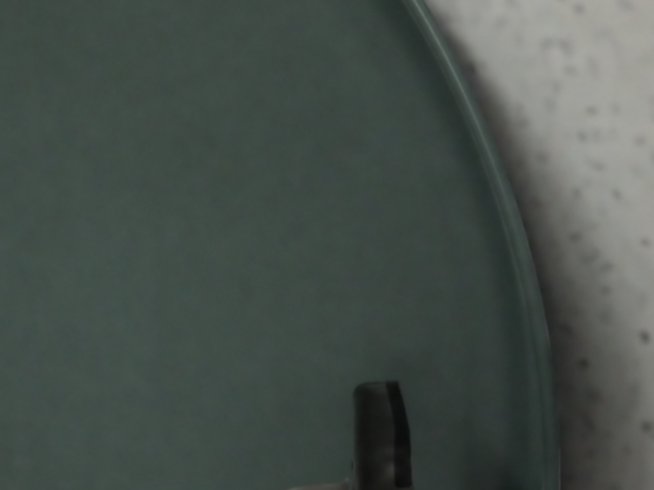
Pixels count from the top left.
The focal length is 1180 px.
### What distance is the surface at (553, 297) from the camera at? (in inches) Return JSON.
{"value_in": 8}

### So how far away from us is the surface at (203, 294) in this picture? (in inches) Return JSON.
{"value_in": 8}

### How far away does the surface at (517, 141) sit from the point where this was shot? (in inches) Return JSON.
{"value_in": 7}

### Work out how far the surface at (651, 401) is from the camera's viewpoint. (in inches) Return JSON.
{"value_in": 8}

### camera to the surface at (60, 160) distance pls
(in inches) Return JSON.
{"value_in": 9}

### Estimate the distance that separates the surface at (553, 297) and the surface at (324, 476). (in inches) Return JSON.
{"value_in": 2}

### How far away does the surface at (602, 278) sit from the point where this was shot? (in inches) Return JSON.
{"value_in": 8}

